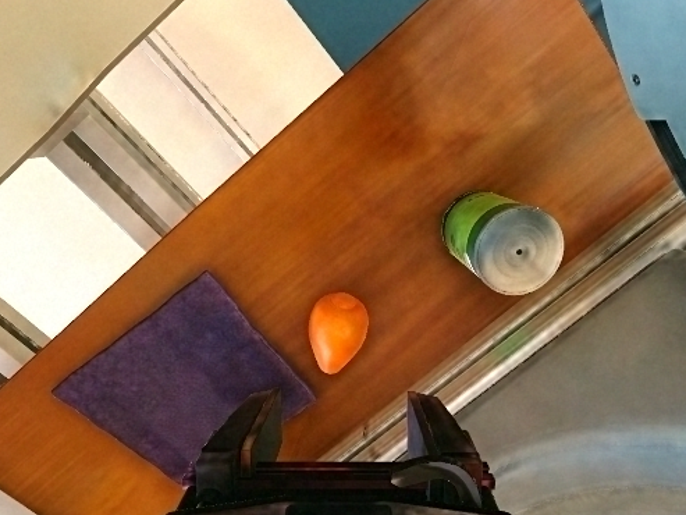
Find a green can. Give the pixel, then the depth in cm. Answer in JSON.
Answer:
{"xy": [507, 238], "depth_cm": 21.2}

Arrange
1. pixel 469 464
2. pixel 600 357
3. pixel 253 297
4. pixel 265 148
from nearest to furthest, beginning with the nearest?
1. pixel 469 464
2. pixel 600 357
3. pixel 265 148
4. pixel 253 297

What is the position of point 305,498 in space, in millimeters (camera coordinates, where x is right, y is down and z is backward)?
(-10, 67, -127)

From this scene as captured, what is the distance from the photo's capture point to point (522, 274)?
21.8 centimetres

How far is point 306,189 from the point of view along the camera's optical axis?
0.838 feet

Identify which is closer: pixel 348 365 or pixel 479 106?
pixel 479 106

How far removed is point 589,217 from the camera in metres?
0.27

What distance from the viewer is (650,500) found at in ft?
0.60

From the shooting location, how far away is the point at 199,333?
266 millimetres

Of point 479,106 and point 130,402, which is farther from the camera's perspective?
point 130,402

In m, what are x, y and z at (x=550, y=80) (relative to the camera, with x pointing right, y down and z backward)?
(0.114, -0.097, -0.250)

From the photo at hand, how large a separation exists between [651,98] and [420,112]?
11.9 cm

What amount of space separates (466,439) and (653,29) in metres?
0.14

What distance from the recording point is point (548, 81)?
0.820 ft

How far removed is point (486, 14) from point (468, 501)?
227 millimetres

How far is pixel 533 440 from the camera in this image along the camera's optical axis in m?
0.21

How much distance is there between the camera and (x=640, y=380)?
0.20 metres
